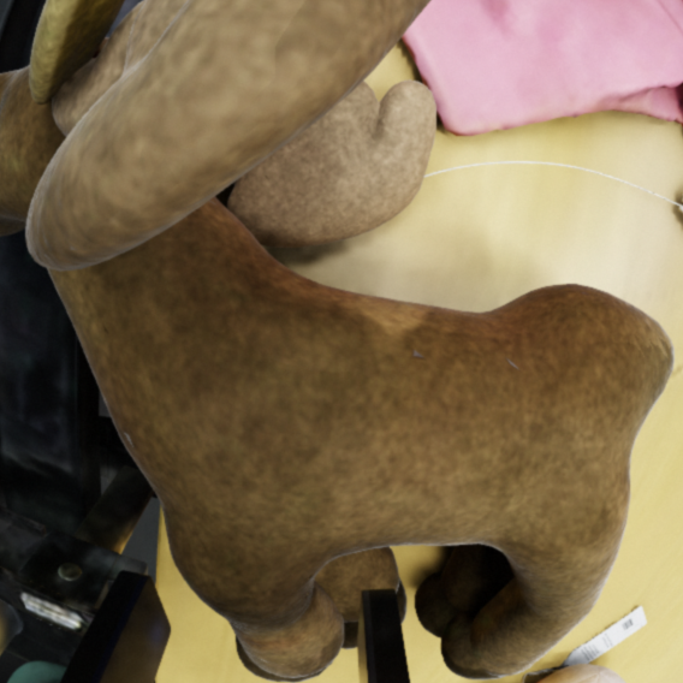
Checking the brown moose at x=334, y=407 against the spot at x=203, y=666, the farther from the camera turns out to be the spot at x=203, y=666.
The distance from the camera to the spot at x=71, y=511 is 12.4 cm.
From the look of it, the spot at x=6, y=287 is 10.2 cm from the camera.
Looking through the camera, the spot at x=453, y=162 is about 10.4 cm away.
